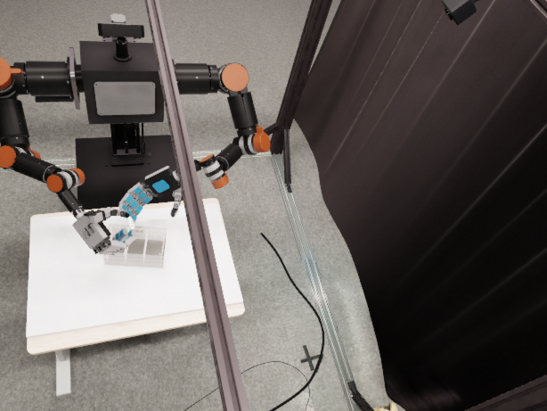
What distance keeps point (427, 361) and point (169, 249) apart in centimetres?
134.5

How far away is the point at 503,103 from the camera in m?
1.810

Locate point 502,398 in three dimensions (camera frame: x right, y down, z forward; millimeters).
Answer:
(684, 579, 1344)

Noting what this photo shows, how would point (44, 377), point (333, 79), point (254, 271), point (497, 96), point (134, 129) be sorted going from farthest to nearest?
1. point (333, 79)
2. point (254, 271)
3. point (134, 129)
4. point (44, 377)
5. point (497, 96)

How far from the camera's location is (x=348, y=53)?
2.915 metres

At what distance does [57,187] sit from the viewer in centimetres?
168.4

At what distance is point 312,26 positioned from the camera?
8.063 ft

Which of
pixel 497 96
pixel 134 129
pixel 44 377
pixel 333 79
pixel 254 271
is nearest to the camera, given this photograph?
pixel 497 96

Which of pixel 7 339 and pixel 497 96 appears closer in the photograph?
pixel 497 96

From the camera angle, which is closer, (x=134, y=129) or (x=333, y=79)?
(x=134, y=129)

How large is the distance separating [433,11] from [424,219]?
1.025m

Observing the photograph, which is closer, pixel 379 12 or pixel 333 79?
pixel 379 12

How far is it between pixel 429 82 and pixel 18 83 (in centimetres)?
179.8

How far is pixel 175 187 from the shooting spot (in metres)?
1.919

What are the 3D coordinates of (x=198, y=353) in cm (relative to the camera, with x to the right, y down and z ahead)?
(-38.7, 76.4, 238.5)

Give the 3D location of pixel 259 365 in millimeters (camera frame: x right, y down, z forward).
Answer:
(-71, 838, 2413)

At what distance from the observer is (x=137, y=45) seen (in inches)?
73.89

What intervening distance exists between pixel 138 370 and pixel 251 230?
3.402ft

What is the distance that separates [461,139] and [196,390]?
1760mm

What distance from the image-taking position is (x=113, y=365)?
2272mm

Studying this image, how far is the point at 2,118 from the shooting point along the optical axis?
1778 millimetres

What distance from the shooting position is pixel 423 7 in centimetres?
217.2

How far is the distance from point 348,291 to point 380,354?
40.4cm
